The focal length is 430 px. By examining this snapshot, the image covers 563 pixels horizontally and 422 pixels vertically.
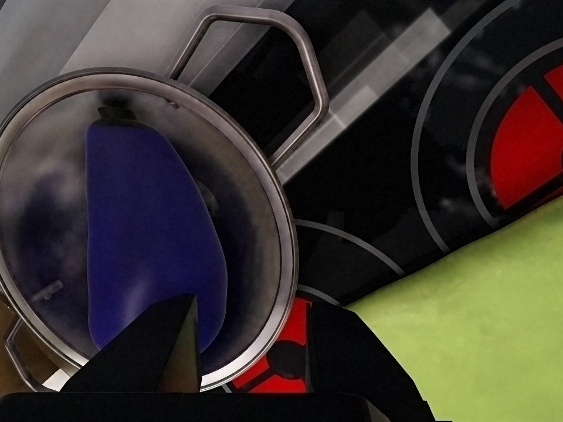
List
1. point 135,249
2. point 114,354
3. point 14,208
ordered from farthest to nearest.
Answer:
point 14,208 → point 135,249 → point 114,354

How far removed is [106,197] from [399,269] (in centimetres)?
8.8

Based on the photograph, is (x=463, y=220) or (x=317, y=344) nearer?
(x=317, y=344)

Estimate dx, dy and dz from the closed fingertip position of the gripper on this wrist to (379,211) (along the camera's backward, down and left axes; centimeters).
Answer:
(-3.1, -2.8, -3.6)

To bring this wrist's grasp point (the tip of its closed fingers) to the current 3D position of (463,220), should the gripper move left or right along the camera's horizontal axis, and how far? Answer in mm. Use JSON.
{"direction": "right", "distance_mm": 59}

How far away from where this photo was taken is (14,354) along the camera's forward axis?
0.476 feet

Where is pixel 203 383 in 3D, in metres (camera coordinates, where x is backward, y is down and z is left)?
(-0.126, 0.051, 0.023)

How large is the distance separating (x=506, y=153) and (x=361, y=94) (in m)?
0.043

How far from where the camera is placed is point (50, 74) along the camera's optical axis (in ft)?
0.466

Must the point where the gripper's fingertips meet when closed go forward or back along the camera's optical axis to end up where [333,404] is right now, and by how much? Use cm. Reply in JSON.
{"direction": "back", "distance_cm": 7.1}

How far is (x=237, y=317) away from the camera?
135mm

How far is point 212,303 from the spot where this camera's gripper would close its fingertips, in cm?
2.5

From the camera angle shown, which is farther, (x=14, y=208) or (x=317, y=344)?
(x=14, y=208)

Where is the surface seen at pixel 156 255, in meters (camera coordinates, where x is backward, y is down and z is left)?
(-0.109, 0.011, 0.032)

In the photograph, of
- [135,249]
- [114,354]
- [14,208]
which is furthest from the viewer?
[14,208]

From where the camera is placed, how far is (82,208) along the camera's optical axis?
14.4 centimetres

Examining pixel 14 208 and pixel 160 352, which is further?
pixel 14 208

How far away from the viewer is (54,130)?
12.3cm

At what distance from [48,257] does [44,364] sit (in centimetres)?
6.7

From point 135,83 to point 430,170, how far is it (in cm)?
8.2

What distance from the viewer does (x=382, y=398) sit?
6.0 cm

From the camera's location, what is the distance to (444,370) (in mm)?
129

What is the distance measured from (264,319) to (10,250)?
0.267ft

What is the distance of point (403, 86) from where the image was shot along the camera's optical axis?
0.117 m

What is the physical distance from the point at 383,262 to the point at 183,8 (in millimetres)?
99

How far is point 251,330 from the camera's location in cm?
12.5

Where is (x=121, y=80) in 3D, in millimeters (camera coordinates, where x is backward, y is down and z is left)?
(-103, -32, 39)
